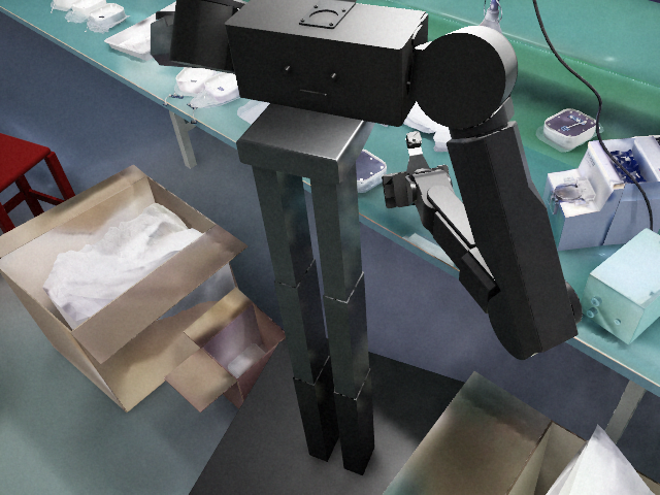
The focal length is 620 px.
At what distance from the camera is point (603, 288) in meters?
1.016

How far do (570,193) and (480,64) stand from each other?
0.504 metres

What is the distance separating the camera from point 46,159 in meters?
2.208

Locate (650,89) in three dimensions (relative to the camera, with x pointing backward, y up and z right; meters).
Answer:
(-1.577, 0.403, 0.815)

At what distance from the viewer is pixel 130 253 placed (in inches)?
75.70

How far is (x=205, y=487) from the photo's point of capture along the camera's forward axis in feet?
4.951

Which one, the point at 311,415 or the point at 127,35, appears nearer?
the point at 311,415

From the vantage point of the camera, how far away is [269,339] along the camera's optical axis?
6.526 feet

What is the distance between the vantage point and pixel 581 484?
3.522 ft

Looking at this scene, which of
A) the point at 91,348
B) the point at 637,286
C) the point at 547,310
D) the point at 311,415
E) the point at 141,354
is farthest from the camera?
the point at 141,354

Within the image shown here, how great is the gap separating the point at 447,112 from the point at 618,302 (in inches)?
17.97

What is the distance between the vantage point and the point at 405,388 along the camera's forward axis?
1.659 metres

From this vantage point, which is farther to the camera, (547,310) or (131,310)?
(131,310)

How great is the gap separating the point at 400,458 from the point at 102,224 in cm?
123.5

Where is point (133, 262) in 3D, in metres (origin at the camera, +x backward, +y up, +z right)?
(-1.871, -0.045, -0.593)

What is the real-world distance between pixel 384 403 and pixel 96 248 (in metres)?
1.018

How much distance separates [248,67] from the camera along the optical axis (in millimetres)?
892
